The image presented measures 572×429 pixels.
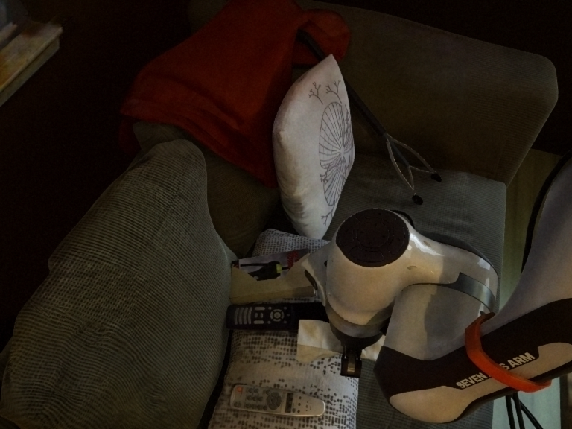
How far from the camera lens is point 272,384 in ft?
2.982

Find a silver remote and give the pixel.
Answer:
(277,401)

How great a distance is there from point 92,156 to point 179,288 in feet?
2.129

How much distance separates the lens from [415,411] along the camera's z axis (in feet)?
1.523

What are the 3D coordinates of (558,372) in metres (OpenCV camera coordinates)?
(0.196, 0.114, 0.361)

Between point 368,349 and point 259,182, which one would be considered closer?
point 368,349

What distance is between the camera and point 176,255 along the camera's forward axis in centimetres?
87.1

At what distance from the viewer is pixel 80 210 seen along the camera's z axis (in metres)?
1.364

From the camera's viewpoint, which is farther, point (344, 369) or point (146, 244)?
point (146, 244)

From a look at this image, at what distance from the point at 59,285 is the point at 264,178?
0.513 metres

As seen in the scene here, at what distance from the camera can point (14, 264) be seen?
1.156 metres

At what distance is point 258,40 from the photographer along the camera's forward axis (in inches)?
44.11

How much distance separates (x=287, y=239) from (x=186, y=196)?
330 mm

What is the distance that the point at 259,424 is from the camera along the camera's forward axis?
0.878 metres

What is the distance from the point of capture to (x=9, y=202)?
42.64 inches

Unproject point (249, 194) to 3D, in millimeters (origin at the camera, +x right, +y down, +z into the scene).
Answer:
(-83, -47, 1154)

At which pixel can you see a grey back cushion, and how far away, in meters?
(103, 366), 0.730 meters

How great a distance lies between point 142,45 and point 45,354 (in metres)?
1.008

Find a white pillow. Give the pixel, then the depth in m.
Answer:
[307,112], 1.084 m
